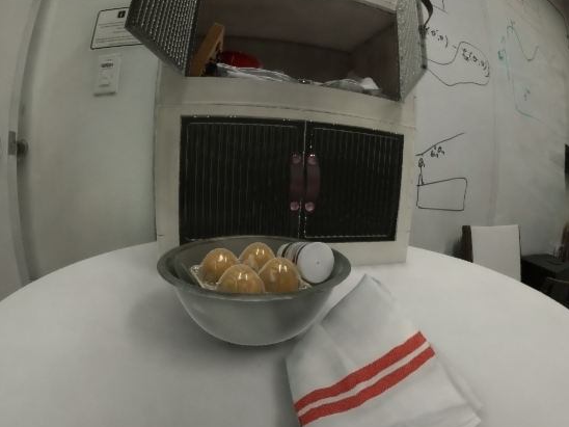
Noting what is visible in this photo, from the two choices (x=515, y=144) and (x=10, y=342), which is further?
(x=515, y=144)

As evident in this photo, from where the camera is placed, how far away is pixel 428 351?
18.5 cm

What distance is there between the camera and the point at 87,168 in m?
0.64

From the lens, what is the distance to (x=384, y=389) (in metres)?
0.17

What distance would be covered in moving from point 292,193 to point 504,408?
397 millimetres

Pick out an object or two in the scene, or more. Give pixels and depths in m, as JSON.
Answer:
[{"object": "white container", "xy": [306, 261], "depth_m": 0.292}]

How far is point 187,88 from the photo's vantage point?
0.40 m

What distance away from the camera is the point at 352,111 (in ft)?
1.52

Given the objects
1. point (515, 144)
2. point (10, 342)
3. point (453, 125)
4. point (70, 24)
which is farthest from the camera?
point (515, 144)

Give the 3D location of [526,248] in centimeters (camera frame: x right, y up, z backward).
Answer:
(128.5, -14.8, -112.6)

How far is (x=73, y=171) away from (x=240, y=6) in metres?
0.59

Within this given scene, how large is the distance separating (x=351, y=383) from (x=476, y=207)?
1.08 m

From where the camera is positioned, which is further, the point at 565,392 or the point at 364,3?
the point at 364,3

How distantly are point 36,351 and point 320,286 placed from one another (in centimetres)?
29.5

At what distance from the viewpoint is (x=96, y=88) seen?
1.993ft

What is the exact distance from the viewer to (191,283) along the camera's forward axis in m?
0.23

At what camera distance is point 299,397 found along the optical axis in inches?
6.56

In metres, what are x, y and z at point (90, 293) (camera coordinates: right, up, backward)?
(-0.280, -0.109, -0.335)
